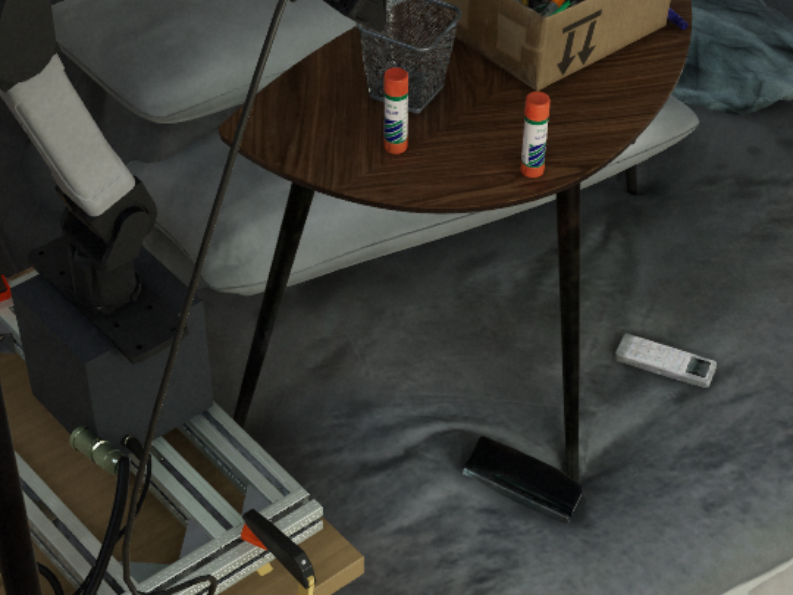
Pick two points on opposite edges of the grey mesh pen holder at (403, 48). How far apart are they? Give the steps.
Real size ≈ 11.1 cm
Opposite edges: (360, 34), (447, 63)
Size in the image = √((447 − 360)² + (63 − 34)²) = 92 px
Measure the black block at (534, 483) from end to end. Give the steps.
Real size ≈ 15.4 cm
Opposite edges: (471, 452), (576, 505)
Size in the image = √((576 − 471)² + (505 − 452)²) = 118 px
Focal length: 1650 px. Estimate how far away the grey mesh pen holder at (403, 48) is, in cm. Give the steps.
Distance from the camera = focal length × real size / size in the image = 1650 × 11.1 / 92 = 199.1 cm
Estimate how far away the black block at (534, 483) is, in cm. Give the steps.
Distance from the camera = focal length × real size / size in the image = 1650 × 15.4 / 118 = 215.3 cm
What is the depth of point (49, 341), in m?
1.684
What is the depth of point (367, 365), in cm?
229.6
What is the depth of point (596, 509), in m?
2.172
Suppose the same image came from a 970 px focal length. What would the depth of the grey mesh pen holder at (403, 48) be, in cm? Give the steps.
Distance from the camera = focal length × real size / size in the image = 970 × 11.1 / 92 = 117.0 cm
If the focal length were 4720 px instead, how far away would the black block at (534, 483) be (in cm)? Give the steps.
Distance from the camera = focal length × real size / size in the image = 4720 × 15.4 / 118 = 616.0 cm
